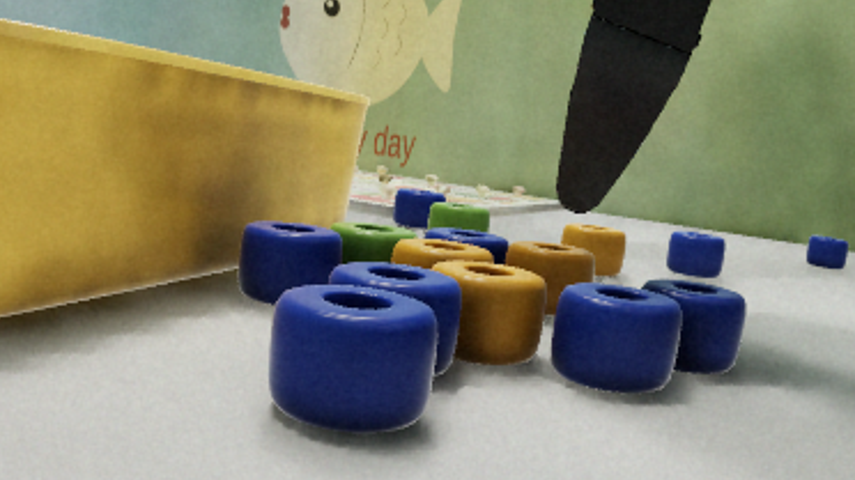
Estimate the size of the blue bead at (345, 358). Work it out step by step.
Physical size ≈ 2.7 cm
Edges: (269, 350), (434, 368)
Size in pixels = √((434 - 269)² + (368 - 350)²) = 166 px
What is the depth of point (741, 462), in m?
0.12
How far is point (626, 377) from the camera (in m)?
0.15
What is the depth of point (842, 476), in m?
0.11
